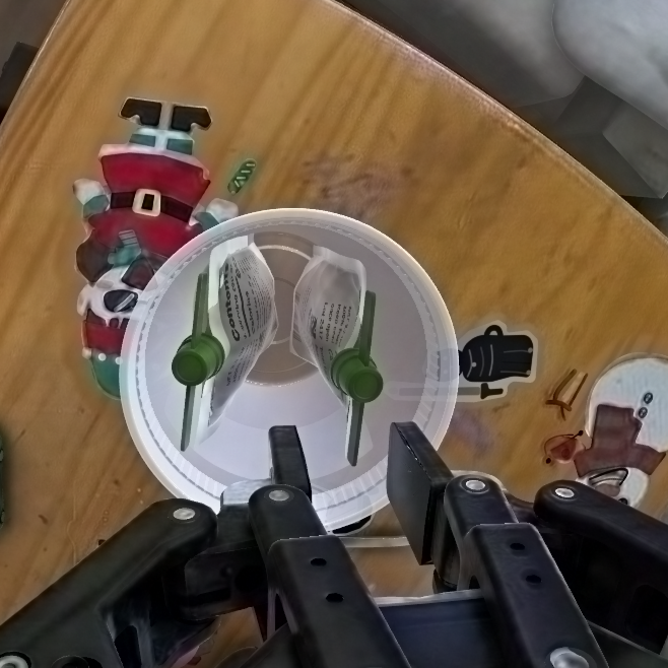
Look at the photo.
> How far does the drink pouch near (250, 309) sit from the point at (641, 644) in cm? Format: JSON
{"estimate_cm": 20.2}
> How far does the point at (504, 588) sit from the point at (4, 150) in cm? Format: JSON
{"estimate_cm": 32.9}
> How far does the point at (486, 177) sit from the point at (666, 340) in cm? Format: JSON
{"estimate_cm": 16.6}
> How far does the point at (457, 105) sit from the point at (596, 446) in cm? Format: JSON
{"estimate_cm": 23.1}
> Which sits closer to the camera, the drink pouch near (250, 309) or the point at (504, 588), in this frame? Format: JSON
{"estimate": "point at (504, 588)"}
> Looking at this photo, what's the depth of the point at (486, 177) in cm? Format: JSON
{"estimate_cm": 34.8}
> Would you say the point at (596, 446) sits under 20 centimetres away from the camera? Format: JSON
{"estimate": false}
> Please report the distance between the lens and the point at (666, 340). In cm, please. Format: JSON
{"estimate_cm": 38.8}
